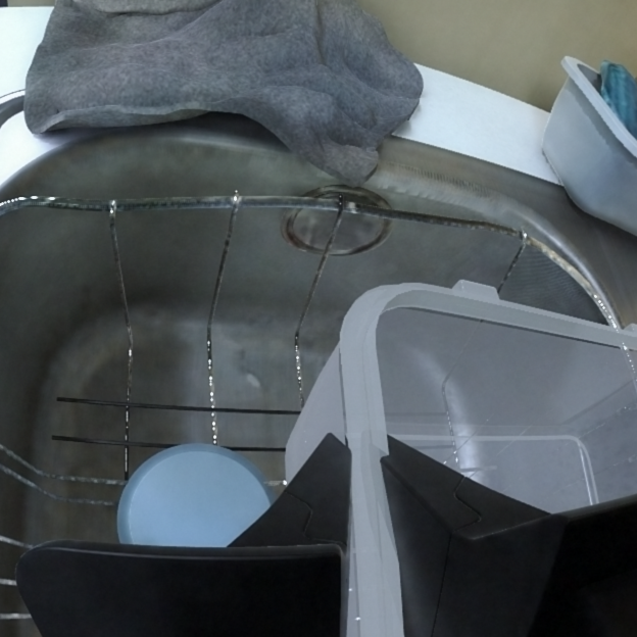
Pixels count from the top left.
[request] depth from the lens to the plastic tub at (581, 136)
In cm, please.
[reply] 27.0 cm.
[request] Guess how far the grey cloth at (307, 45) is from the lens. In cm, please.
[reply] 24.1 cm.
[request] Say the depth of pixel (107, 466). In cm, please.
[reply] 29.7 cm.
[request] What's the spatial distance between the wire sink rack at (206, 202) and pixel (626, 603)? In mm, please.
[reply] 197 mm.
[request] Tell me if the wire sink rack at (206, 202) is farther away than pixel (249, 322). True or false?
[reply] False.
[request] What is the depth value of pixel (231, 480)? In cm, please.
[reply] 21.8 cm.
